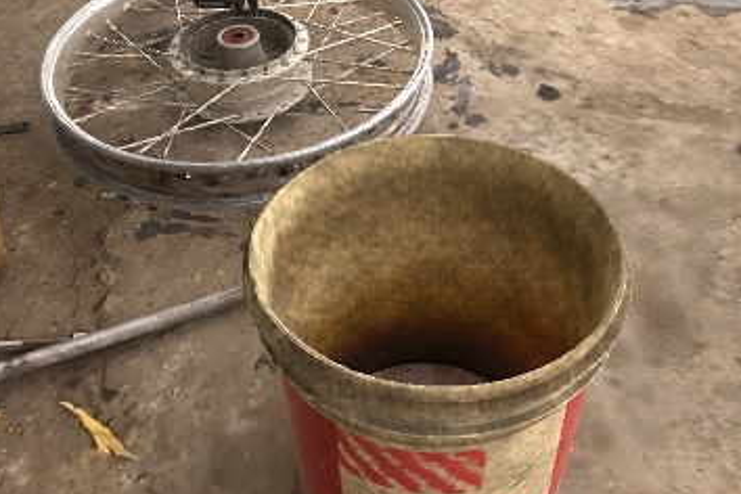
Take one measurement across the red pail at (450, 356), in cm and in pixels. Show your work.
Actual size ≈ 20.3 cm
Opposite edges: (286, 406), (629, 304)
Size in the image = √((629 − 286)² + (406 − 304)²) = 358 px
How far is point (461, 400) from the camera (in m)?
0.44
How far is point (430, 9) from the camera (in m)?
1.18
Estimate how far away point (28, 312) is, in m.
0.80
